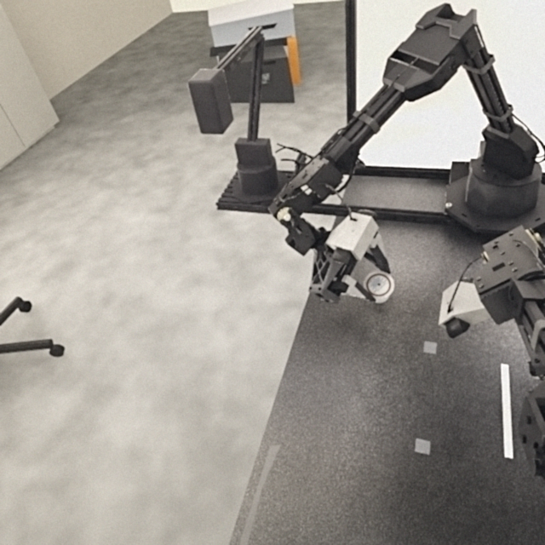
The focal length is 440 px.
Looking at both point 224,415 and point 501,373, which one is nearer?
point 501,373

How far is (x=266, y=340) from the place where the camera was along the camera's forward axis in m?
1.712

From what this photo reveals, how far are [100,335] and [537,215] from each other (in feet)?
5.329

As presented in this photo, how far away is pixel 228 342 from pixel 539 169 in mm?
1212

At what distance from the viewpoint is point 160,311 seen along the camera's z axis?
1.900 metres

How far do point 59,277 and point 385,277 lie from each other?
1.859m

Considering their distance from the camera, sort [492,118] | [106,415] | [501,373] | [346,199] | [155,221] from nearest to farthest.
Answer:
[501,373] < [492,118] < [346,199] < [106,415] < [155,221]

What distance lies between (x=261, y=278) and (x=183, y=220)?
0.646 m

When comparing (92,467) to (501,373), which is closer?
(501,373)

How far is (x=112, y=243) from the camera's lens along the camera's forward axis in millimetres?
2287

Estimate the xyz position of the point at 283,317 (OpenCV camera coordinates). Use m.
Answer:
(0.046, 0.179, 1.780)

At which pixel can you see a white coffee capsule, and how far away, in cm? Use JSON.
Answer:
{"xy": [381, 289], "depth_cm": 75.8}

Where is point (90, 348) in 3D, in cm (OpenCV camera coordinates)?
(-74.0, 31.0, 180.5)

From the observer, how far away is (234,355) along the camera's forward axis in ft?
5.515

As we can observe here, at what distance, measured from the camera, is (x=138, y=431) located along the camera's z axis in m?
1.513

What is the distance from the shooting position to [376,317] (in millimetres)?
789

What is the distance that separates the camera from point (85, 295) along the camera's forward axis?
80.27 inches

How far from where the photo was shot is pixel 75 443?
1.514 m
